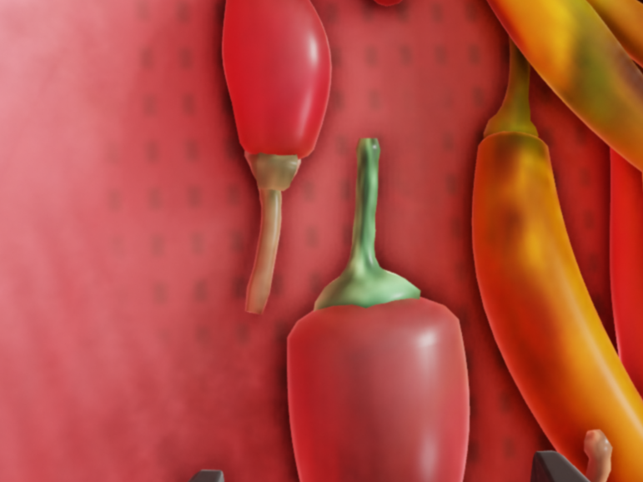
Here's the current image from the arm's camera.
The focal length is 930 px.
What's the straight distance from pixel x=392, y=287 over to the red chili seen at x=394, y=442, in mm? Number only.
20
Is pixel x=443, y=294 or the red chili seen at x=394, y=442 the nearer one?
red chili seen at x=394, y=442
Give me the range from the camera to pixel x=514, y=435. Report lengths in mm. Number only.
141
